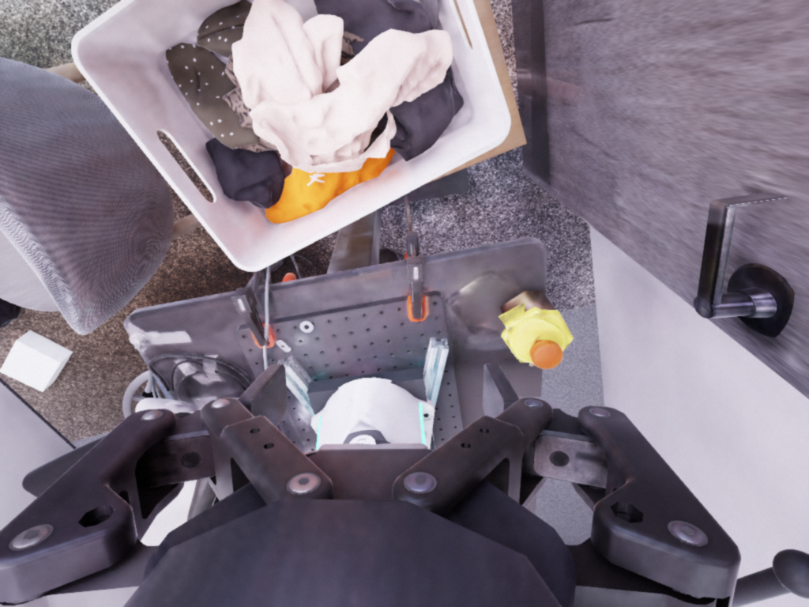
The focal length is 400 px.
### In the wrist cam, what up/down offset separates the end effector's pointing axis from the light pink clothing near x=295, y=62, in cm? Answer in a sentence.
To bring the jaws onto the light pink clothing near x=295, y=62 vertically in the wrist view, the gripper should travel 23.1 centimetres up.

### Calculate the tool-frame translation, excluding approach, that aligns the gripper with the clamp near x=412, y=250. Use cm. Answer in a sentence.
Before approaching the clamp near x=412, y=250, the arm must first move 2.0 centimetres right and 2.5 centimetres up.

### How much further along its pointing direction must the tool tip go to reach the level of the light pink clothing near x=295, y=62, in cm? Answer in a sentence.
For the fingertips to be even with the light pink clothing near x=295, y=62, the arm must advance 30.4 centimetres.

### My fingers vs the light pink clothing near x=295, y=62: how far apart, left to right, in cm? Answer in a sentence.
Lining my fingers up with the light pink clothing near x=295, y=62 takes a sideways move of 10.8 centimetres left.

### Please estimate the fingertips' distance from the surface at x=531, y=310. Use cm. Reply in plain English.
Straight-line range from the fingertips to the surface at x=531, y=310: 38.8 centimetres.

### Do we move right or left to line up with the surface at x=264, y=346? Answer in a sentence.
Horizontally, the surface at x=264, y=346 is offset from the gripper to the left.

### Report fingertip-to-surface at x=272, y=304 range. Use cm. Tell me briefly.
Distance from the fingertips to the surface at x=272, y=304: 42.7 centimetres.

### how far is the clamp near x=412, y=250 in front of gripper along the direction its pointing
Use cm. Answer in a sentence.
The approach depth from the fingertips to the clamp near x=412, y=250 is about 37.6 centimetres.

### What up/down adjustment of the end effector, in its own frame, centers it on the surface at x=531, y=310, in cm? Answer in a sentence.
In the tool frame, the vertical correction needed to align with the surface at x=531, y=310 is 5.1 centimetres down.

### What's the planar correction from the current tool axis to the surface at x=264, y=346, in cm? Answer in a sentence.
The alignment correction needed for the surface at x=264, y=346 in the gripper's own frame is 19.1 centimetres left and 11.1 centimetres down.

